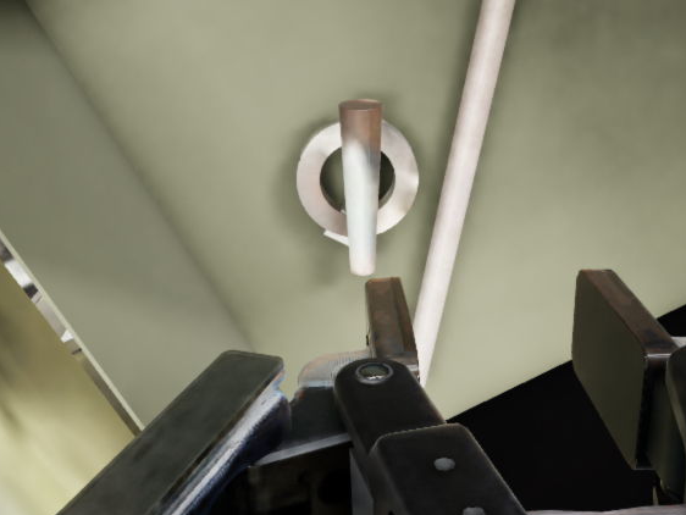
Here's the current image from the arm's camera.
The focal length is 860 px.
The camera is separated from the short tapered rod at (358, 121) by 16.8 inches.
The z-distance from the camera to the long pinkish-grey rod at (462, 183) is 18.2 inches.
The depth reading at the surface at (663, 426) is 5.1 inches.
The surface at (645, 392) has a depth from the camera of 5.3 inches.
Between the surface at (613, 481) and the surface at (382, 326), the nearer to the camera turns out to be the surface at (382, 326).
